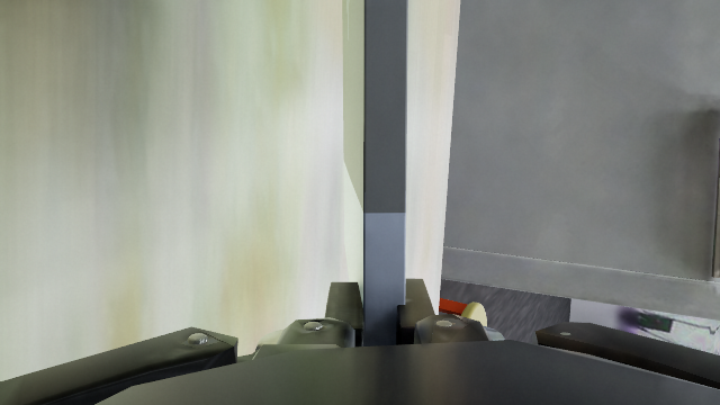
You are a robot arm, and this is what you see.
the spot at (609,119) depth from viewpoint ... 1.3 meters.
the spot at (287,300) distance to camera ... 0.4 meters.
depth to the spot at (608,162) ... 1.3 meters.
which nearer the spot at (561,244) vs the thin book located at (367,138) ... The thin book located at (367,138).
depth reading for the spot at (563,255) ... 1.3 meters.
straight-line distance the thin book located at (367,138) to the spot at (563,255) ... 1.3 meters.
3D dist the spot at (287,300) to the spot at (561,244) ... 1.0 meters.
the spot at (691,2) depth (from camera) ... 1.3 meters.
